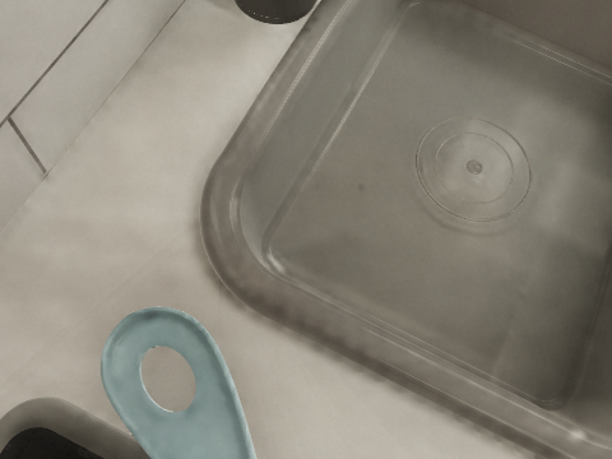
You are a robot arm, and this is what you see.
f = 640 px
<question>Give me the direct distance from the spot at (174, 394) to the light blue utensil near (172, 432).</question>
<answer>Best guess: 3.8 centimetres.</answer>
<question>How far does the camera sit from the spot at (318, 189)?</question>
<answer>Looks like 29.6 centimetres.</answer>
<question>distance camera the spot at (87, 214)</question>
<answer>Maybe 21.4 centimetres.</answer>
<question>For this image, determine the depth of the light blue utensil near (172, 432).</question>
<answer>Somewhere near 15.6 centimetres.</answer>
